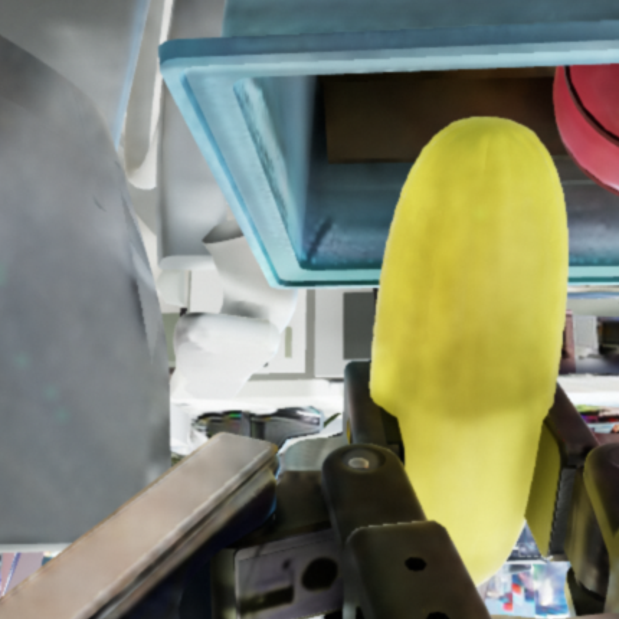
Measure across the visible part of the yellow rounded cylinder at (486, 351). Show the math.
Real size ~ 3.0 cm
Edge pixels: (373, 338), (559, 360)
Size in the image = sqrt((559 - 373)**2 + (360 - 338)**2) = 187 px
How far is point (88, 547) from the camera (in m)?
0.10
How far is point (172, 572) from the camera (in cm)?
10.0
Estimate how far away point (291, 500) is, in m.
0.12
